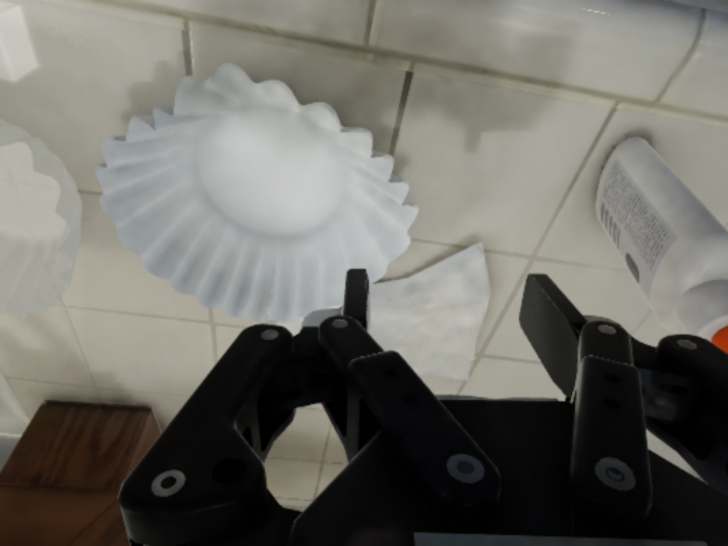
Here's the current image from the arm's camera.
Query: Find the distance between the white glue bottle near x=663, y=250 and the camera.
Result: 21.1 centimeters.
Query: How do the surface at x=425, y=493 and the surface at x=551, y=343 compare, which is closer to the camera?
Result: The surface at x=425, y=493.
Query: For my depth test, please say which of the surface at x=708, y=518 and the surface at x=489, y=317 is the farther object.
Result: The surface at x=489, y=317.
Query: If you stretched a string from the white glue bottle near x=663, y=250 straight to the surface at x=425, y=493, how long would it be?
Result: 18.8 centimeters.
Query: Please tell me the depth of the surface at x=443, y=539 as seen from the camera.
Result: 6.9 centimeters.
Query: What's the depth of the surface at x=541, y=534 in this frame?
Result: 7.3 centimeters.
